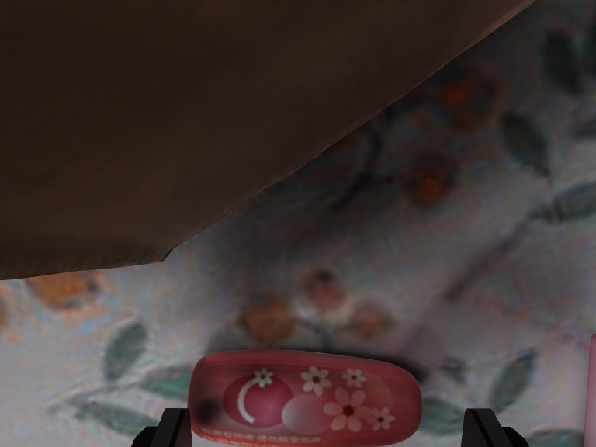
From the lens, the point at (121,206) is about 122 millimetres away.
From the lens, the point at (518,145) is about 173 millimetres away.
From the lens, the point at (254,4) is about 75 millimetres away.
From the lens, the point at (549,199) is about 179 millimetres away.
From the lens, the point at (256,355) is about 181 millimetres away.
